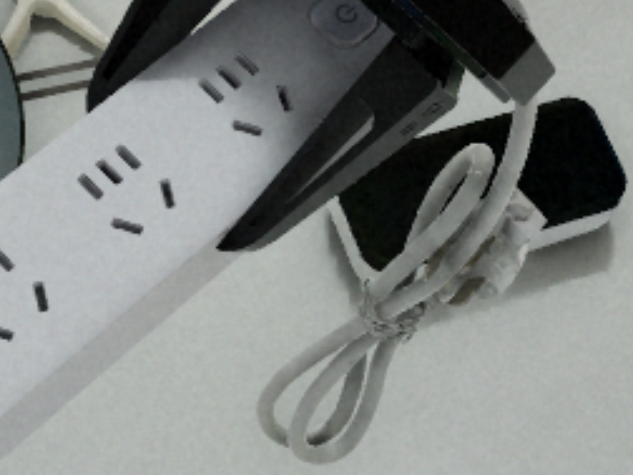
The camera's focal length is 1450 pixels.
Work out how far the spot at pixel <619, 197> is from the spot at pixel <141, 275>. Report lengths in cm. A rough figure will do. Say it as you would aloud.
Thirty-two centimetres.
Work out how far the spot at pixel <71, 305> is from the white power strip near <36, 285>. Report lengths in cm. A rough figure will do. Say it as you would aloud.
One centimetre.
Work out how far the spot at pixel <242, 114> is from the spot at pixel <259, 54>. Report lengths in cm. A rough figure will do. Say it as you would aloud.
Two centimetres.
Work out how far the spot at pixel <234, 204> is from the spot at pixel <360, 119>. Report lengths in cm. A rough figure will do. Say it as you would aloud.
Four centimetres.
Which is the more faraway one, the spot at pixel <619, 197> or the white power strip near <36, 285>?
The spot at pixel <619, 197>.
